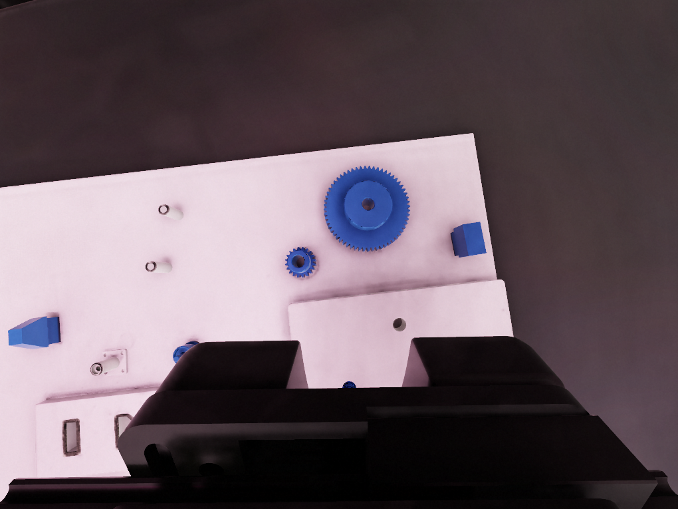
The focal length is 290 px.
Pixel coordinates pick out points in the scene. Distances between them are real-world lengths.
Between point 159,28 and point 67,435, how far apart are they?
0.314 m

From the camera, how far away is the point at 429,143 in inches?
8.75

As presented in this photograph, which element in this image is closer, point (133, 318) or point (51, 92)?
point (133, 318)

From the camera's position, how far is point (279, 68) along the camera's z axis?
0.773 ft

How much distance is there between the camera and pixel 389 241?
0.206 metres

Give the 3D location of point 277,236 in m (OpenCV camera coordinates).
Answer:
(-0.046, -0.013, 0.217)

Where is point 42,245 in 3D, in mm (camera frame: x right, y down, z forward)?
(-224, -7, 219)

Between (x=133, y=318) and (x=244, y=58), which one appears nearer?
(x=133, y=318)

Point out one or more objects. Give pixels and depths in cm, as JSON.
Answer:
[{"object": "small blue block", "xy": [39, 335], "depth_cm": 19.7}, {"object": "large blue gear", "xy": [341, 219], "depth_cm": 20.8}, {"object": "small blue gear", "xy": [302, 273], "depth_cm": 20.4}]

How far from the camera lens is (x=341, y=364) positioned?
196 mm

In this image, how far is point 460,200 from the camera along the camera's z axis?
0.716 feet

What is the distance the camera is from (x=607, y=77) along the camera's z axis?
9.12 inches

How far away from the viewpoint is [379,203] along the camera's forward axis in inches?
7.78

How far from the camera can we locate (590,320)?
215 millimetres

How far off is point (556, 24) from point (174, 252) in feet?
1.159

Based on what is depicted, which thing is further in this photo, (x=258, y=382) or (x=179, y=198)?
(x=179, y=198)

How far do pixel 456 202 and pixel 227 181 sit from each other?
17.5 cm

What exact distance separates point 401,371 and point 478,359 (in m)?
0.164
